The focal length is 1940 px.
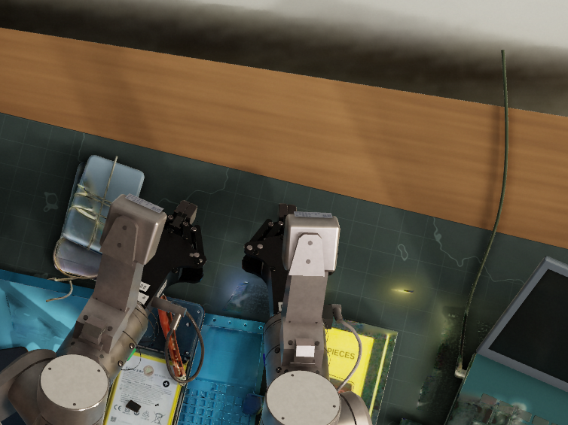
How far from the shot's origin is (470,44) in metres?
2.091

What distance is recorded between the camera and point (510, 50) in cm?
209.5

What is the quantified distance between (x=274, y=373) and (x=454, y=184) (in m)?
0.320

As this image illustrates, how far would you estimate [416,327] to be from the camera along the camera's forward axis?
190.9cm

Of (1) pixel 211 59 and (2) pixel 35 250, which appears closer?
(2) pixel 35 250

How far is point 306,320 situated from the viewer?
173.3 cm

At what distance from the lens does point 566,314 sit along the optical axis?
1745 millimetres

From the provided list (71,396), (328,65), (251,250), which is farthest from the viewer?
(328,65)

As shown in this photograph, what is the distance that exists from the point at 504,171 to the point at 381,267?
0.515 ft

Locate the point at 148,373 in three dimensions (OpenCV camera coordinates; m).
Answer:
(-0.131, 0.156, 1.876)

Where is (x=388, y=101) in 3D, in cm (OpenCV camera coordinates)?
(10.5, -11.1, 194.6)

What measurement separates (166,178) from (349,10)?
269 millimetres

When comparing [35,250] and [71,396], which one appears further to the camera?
[35,250]

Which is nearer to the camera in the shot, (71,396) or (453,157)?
(71,396)

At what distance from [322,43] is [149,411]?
1.652ft

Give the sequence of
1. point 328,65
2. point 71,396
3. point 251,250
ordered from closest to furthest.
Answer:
1. point 71,396
2. point 251,250
3. point 328,65

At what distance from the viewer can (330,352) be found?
186.4 centimetres

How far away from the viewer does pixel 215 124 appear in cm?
193.5

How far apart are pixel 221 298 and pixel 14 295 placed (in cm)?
20.1

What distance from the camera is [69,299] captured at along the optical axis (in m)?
1.896

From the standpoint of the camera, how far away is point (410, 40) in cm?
210.3

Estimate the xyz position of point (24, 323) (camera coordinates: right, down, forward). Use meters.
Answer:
(-0.252, 0.108, 1.890)

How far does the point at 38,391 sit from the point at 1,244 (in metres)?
0.281
